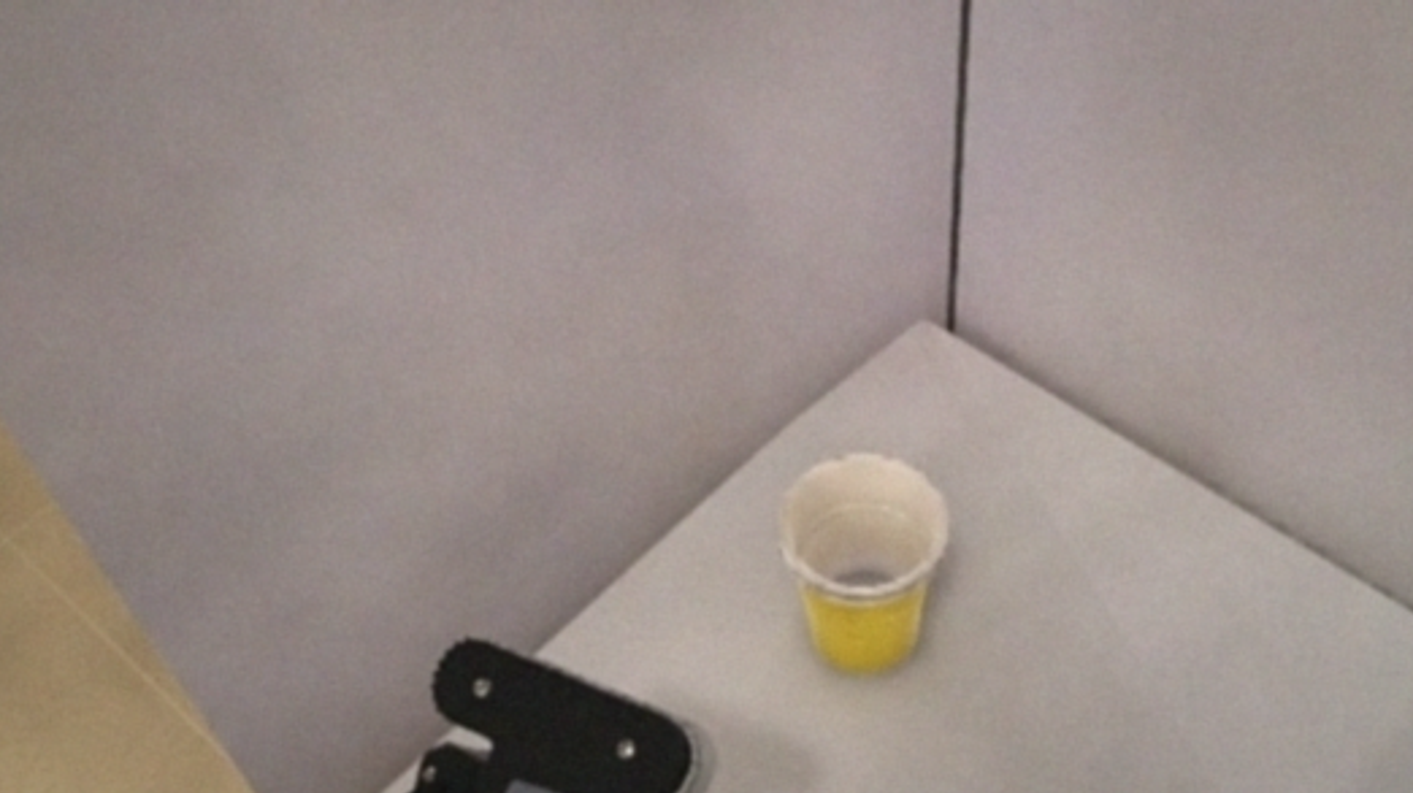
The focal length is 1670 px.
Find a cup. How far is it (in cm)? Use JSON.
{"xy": [881, 537], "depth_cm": 76.1}
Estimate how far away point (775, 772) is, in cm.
74.1
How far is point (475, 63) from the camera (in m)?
0.56
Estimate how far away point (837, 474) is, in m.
0.73
